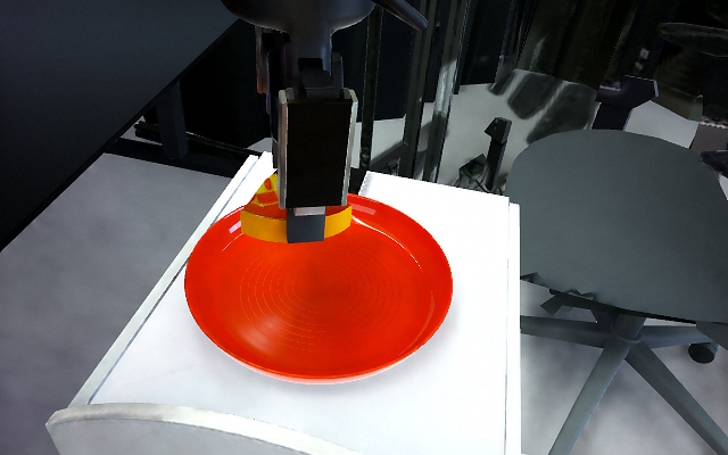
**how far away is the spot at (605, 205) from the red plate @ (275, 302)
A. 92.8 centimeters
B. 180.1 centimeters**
A

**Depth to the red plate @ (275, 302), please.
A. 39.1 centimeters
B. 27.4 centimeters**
A

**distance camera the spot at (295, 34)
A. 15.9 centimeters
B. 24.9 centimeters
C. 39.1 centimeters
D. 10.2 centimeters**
B

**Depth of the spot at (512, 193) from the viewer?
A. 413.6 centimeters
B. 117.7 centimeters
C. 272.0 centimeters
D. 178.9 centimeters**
B

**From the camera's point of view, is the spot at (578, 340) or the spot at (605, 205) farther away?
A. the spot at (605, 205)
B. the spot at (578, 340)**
B

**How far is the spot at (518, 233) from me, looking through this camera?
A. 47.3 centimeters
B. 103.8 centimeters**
A

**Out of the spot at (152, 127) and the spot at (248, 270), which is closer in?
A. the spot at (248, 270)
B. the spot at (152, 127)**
A

